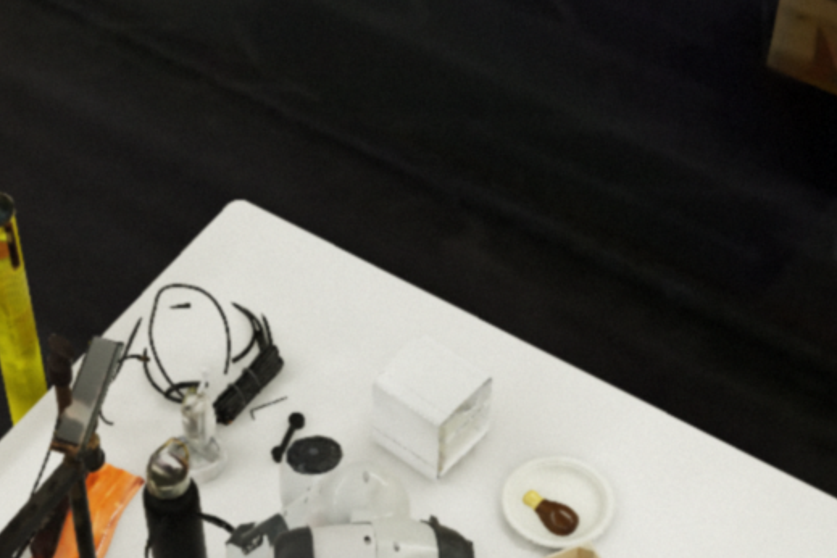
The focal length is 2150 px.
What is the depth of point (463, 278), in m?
4.21
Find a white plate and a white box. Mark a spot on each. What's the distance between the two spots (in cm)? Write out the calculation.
White plate: pixel (589, 487), depth ≈ 295.1 cm
White box: pixel (428, 387), depth ≈ 290.9 cm
Offset in the image plane ≈ 26.5 cm
Depth offset = 295.1 - 290.9 = 4.2 cm
Total distance = √(offset in the image plane² + depth offset²) = √(26.5² + 4.2²) = 26.8 cm
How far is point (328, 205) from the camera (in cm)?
436.0
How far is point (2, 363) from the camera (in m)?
3.28
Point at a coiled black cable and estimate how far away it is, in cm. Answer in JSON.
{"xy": [224, 416], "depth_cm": 306.6}
